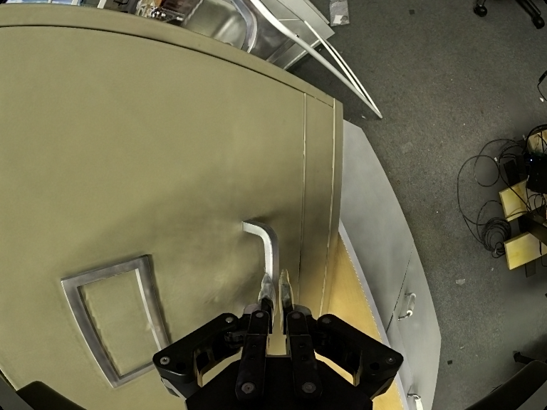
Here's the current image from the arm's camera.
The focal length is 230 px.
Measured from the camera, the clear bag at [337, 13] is 107.4 centimeters away.
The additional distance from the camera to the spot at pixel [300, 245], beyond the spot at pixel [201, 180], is 12.8 centimeters.
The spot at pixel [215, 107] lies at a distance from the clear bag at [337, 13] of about 152.3 centimeters.
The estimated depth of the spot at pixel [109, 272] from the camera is 10.2 centimeters.
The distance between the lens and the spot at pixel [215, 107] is 15.0 centimeters.
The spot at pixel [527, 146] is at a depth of 57.0 centimeters.
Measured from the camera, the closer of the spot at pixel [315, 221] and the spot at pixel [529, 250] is the spot at pixel [315, 221].
